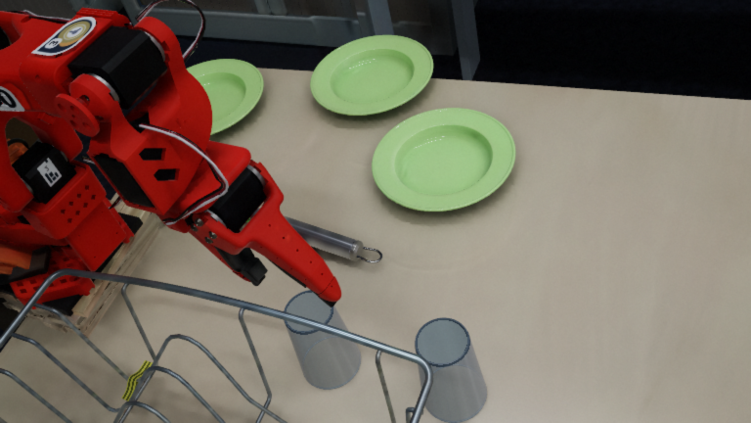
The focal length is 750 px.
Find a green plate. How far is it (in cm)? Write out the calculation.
Location: (365, 82)
Endpoints: (311, 90), (433, 59)
Size in the image = √((433 − 311)² + (90 − 59)²) = 126 px
Real size ≈ 12.7 cm
Distance = focal length × real size / size in the image = 750 × 12.7 / 126 = 75.6 cm
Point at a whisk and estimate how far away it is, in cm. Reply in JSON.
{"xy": [312, 238], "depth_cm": 62.3}
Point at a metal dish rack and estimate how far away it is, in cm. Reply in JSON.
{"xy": [410, 356], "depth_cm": 43.8}
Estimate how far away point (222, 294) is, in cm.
62.5
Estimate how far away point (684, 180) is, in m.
0.61
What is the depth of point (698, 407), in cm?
48.4
